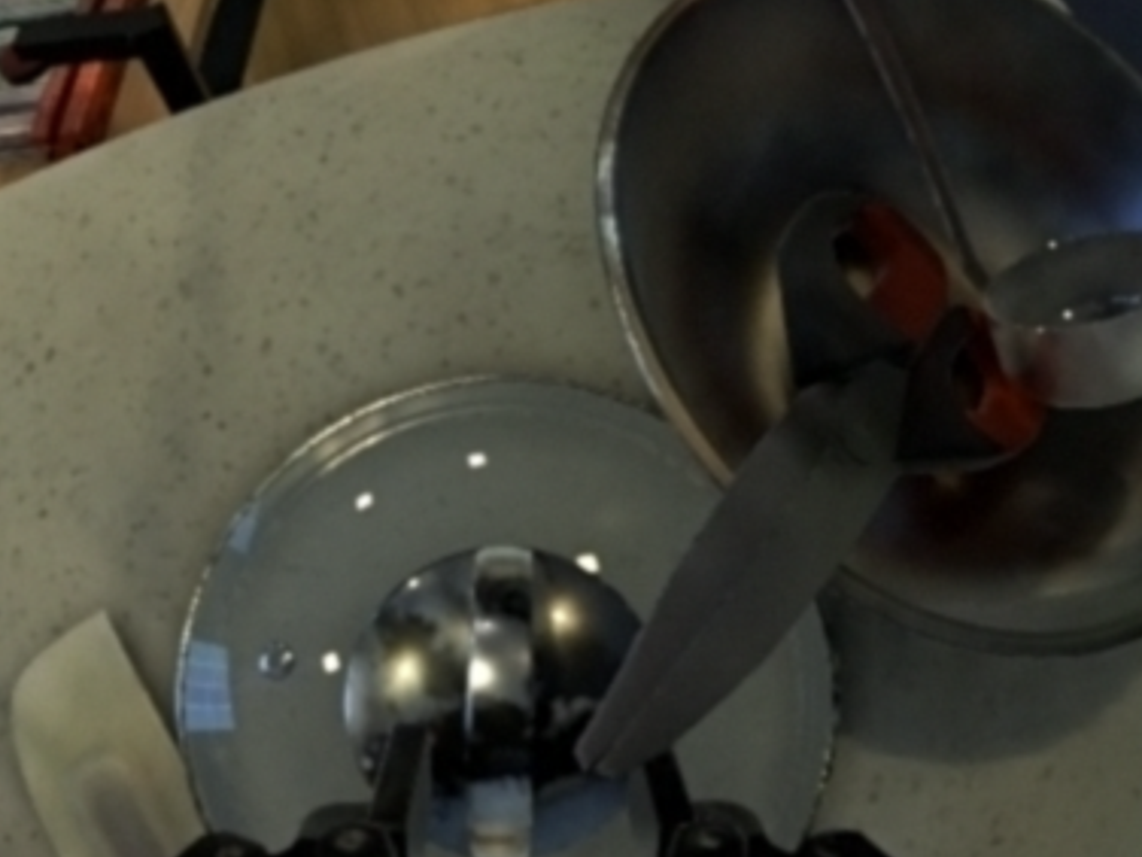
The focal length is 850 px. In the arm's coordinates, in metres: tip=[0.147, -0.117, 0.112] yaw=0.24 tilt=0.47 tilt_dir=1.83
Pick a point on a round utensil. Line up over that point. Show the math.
Round utensil: at (1113, 311)
Going straight down, the gripper lands at: (527, 758)
Offset right in the picture ≈ 0.184 m
Offset up in the picture ≈ 0.117 m
Picture right, in the arm's axes = (cos(yaw), sin(yaw)) = (cos(0.24), sin(0.24)) = (0.971, 0.238)
Picture up, in the arm's axes = (-sin(yaw), cos(yaw)) = (-0.238, 0.971)
Move = offset right · picture right + offset up · picture up = 0.184 · (0.971, 0.238) + 0.117 · (-0.238, 0.971) = (0.151, 0.157) m
New position = tip + move = (0.147, -0.117) + (0.151, 0.157) = (0.298, 0.040) m
Distance to move = √(0.151² + 0.157²) = 0.218 m
Lined up already (within 0.02 m)? 0.218 ≥ 0.02, so no
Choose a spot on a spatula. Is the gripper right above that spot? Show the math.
Spatula: at (141, 797)
Going straight down, the gripper lands at: (527, 758)
Offset right in the picture ≈ -0.103 m
Offset up in the picture ≈ -0.019 m
Picture right, in the arm's axes = (cos(yaw), sin(yaw)) = (cos(0.24), sin(0.24)) = (0.971, 0.238)
Picture up, in the arm's axes = (-sin(yaw), cos(yaw)) = (-0.238, 0.971)
Move = offset right · picture right + offset up · picture up = -0.103 · (0.971, 0.238) + (-0.019) · (-0.238, 0.971) = (-0.095, -0.043) m
New position = tip + move = (0.147, -0.117) + (-0.095, -0.043) = (0.052, -0.160) m
Distance to move = √((-0.095)² + (-0.043)²) = 0.104 m
Lined up (within 0.02 m)? 0.104 ≥ 0.02, so no
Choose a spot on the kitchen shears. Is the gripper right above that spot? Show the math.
Kitchen shears: at (851, 393)
Going straight down, the gripper lands at: (527, 758)
Offset right in the picture ≈ 0.072 m
Offset up in the picture ≈ 0.077 m
Picture right, in the arm's axes = (cos(yaw), sin(yaw)) = (cos(0.24), sin(0.24)) = (0.971, 0.238)
Picture up, in the arm's axes = (-sin(yaw), cos(yaw)) = (-0.238, 0.971)
Move = offset right · picture right + offset up · picture up = 0.072 · (0.971, 0.238) + 0.077 · (-0.238, 0.971) = (0.052, 0.092) m
New position = tip + move = (0.147, -0.117) + (0.052, 0.092) = (0.199, -0.025) m
Distance to move = √(0.052² + 0.092²) = 0.106 m
Lined up (within 0.02 m)? 0.106 ≥ 0.02, so no
